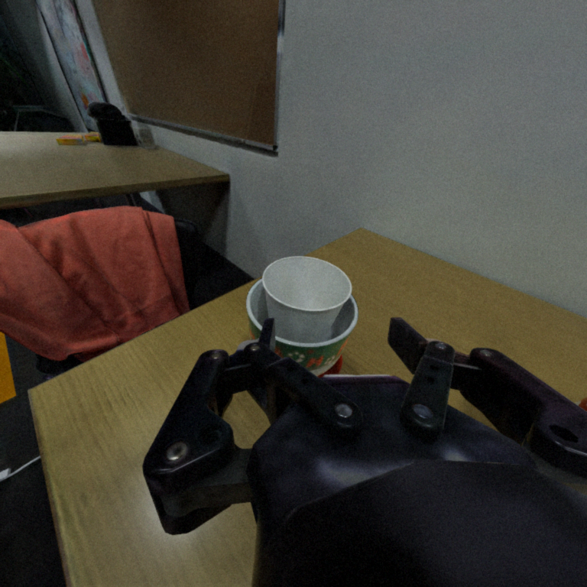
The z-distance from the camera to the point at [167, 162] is 130.1 centimetres.
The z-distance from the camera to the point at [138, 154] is 139.3 centimetres.
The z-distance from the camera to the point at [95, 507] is 21.7 centimetres.
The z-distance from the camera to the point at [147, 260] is 56.7 centimetres.
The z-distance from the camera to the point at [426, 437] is 6.5 centimetres.
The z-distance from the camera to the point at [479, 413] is 32.5 centimetres.
